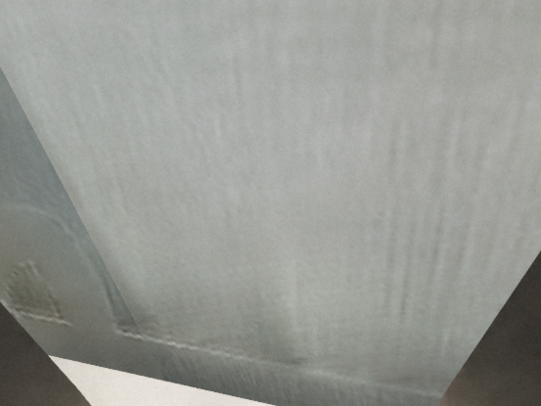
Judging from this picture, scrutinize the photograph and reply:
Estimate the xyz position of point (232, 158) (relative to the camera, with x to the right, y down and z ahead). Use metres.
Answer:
(-0.015, -0.017, 0.182)

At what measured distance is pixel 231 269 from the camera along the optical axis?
224 mm

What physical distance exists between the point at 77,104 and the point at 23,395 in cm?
15.3

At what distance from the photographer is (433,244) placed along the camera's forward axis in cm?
17.7

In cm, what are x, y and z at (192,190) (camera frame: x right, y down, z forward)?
(-3.3, -0.5, 19.9)

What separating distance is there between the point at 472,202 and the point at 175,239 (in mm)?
134

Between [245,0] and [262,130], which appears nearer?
[245,0]

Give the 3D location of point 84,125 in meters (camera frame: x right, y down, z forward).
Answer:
(-0.077, -0.032, 0.195)

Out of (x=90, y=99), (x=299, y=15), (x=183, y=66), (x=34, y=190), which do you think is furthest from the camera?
(x=34, y=190)

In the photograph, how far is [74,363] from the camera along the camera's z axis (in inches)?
8.10

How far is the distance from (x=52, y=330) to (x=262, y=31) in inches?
10.59

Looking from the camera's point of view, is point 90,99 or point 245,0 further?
point 90,99

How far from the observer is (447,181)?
159mm

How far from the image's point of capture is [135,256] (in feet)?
0.790

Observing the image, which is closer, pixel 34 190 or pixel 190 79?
pixel 190 79

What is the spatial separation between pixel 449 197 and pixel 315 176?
5.0cm

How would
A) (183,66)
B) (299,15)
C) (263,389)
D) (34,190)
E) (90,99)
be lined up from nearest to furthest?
1. (299,15)
2. (183,66)
3. (90,99)
4. (34,190)
5. (263,389)

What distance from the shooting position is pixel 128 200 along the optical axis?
0.215 meters

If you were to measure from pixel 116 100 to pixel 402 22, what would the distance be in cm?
11.0

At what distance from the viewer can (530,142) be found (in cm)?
14.2

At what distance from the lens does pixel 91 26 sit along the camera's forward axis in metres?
0.166

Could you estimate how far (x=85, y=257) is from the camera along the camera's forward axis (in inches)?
10.02

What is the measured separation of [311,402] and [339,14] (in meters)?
0.230
